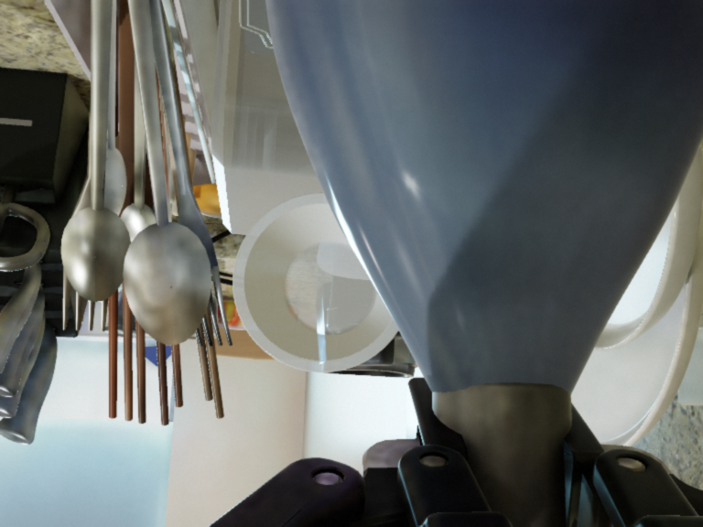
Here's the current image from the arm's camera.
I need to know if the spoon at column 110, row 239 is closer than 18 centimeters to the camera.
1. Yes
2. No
2

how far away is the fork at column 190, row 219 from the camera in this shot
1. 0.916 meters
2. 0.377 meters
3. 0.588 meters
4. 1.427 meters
2

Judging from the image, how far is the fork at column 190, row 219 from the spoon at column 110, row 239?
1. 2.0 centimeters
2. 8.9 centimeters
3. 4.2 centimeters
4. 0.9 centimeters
3

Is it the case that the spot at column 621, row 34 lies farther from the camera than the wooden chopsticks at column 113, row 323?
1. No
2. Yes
1

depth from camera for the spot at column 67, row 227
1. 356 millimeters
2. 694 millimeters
1

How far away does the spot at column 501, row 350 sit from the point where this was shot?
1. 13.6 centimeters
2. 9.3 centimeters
1

